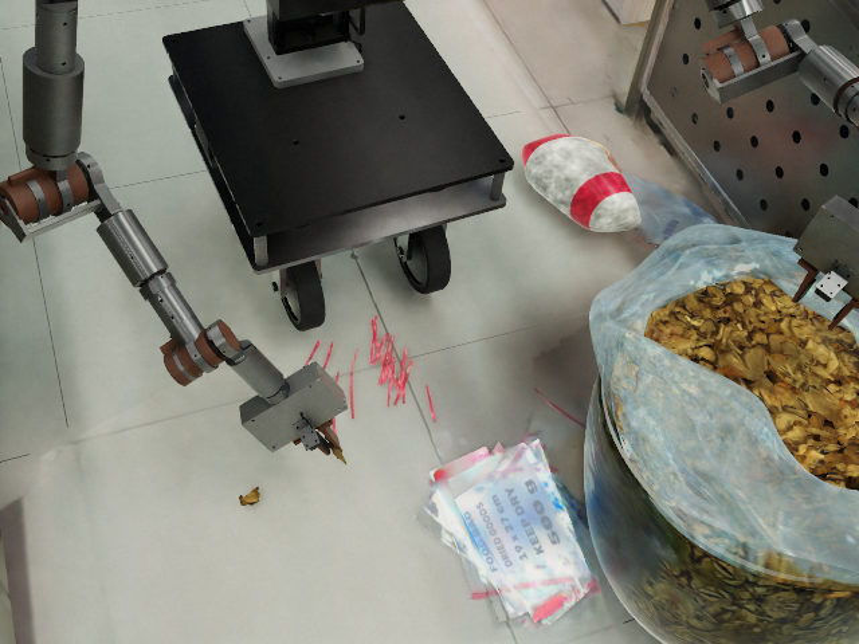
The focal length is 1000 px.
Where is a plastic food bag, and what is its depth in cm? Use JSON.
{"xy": [538, 564], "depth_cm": 166.5}
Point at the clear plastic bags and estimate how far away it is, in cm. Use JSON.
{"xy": [479, 454], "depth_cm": 179.2}
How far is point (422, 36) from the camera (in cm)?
189.5
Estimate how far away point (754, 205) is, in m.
2.01
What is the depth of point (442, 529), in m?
1.70
